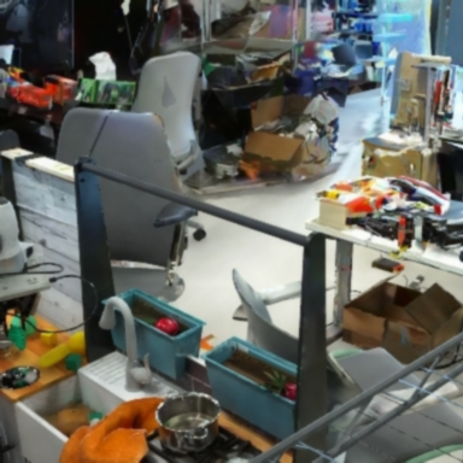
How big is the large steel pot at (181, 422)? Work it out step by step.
Actual size ≈ 12.9 cm
Edges: (156, 419), (218, 423)
Apparent size = √((218 − 156)² + (423 − 419)²) = 62 px
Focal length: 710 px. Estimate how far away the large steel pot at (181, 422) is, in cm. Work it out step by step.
Depth = focal length × actual size ÷ apparent size = 710 × 12.9 ÷ 62 = 147.7 cm
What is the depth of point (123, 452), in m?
1.383
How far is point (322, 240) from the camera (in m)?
1.212
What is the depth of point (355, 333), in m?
2.945
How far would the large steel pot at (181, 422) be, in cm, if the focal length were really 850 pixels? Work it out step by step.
Depth = focal length × actual size ÷ apparent size = 850 × 12.9 ÷ 62 = 176.9 cm
